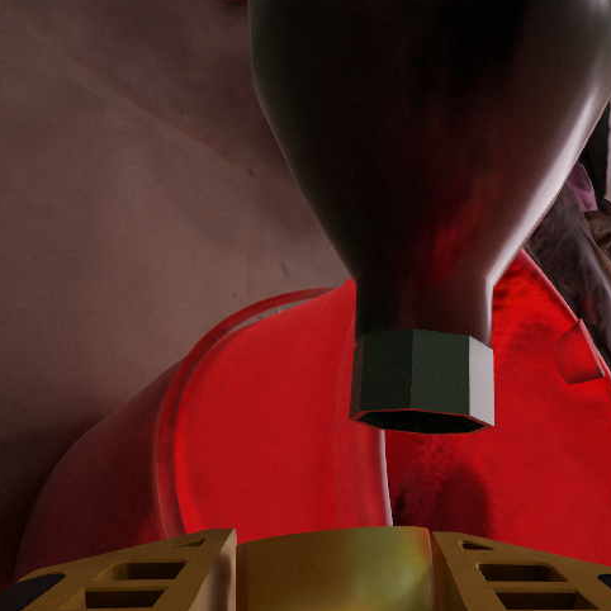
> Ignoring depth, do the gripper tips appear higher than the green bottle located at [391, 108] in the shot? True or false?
False.
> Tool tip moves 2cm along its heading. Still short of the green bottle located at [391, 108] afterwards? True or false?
False
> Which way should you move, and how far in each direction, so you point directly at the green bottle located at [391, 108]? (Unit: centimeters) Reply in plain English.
1.0cm right and 8.2cm up, then it's aligned.
